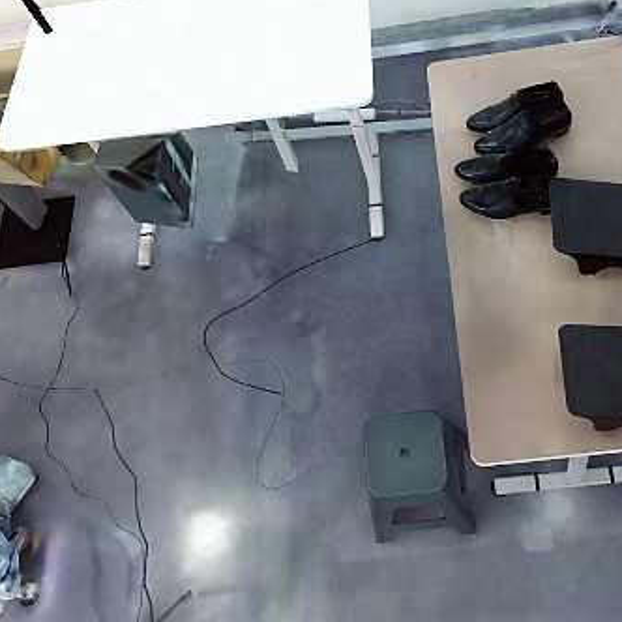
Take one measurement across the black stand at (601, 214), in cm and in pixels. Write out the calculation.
Actual size ≈ 22.6 cm
Edge pixels: (600, 181), (603, 269)
Size in pixels = sqrt((603 - 600)^2 + (269 - 181)^2) = 88 px
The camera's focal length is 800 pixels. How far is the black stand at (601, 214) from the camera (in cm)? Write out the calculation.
Distance = focal length * actual size / size in pixels = 800 * 22.6 / 88 = 205.5 cm
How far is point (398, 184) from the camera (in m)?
3.280
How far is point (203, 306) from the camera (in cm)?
312.7
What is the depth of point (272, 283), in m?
3.134
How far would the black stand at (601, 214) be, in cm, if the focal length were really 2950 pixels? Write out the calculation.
Distance = focal length * actual size / size in pixels = 2950 * 22.6 / 88 = 757.6 cm
